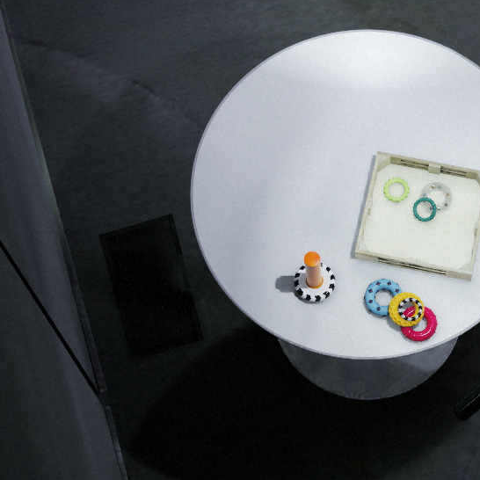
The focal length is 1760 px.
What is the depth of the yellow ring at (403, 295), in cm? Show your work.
True size ≈ 8.8 cm
Opposite edges: (406, 291), (406, 326)
Size in pixels = 326 − 291 = 35 px
Distance from the camera = focal length × true size ÷ size in pixels = 1760 × 8.8 ÷ 35 = 442.5 cm
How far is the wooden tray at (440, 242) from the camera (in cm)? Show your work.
True size ≈ 28.6 cm
Opposite edges: (412, 269), (433, 161)
Size in pixels = √((433 − 412)² + (269 − 161)²) = 110 px
Distance from the camera = focal length × true size ÷ size in pixels = 1760 × 28.6 ÷ 110 = 457.6 cm
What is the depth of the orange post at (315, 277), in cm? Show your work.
True size ≈ 10.3 cm
Opposite edges: (305, 299), (323, 263)
Size in pixels = √((323 − 305)² + (299 − 263)²) = 40 px
Distance from the camera = focal length × true size ÷ size in pixels = 1760 × 10.3 ÷ 40 = 453.2 cm
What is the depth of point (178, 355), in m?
5.495
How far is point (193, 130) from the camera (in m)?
5.737
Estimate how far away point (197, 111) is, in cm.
575.9
